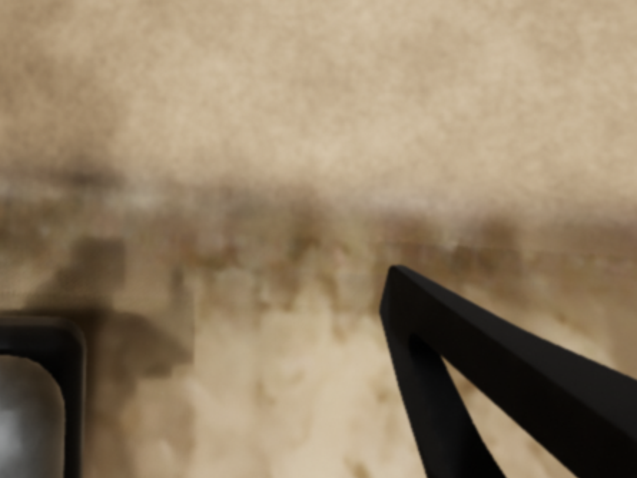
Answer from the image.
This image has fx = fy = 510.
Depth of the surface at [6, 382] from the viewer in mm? ~274mm
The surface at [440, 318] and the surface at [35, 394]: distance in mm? ~276mm
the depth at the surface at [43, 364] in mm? ~338mm
